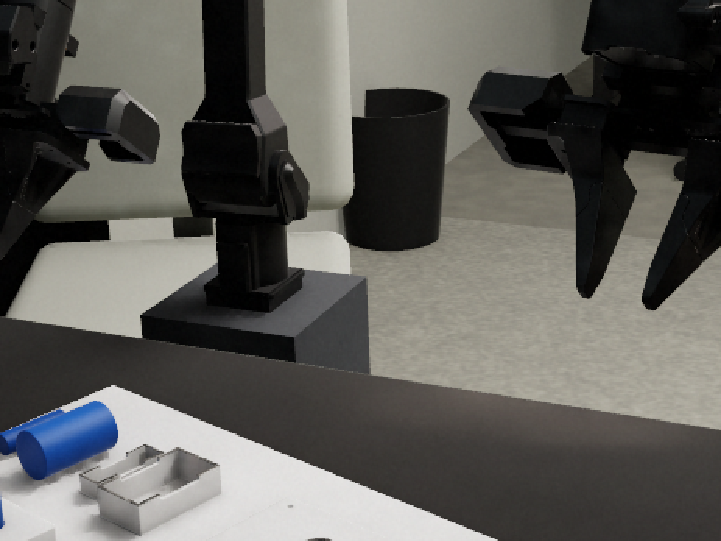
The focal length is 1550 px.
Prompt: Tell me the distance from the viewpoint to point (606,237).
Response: 28.4 inches

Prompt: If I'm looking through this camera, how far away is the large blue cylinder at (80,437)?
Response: 38.5 inches

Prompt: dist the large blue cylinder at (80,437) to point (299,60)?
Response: 58.1 inches

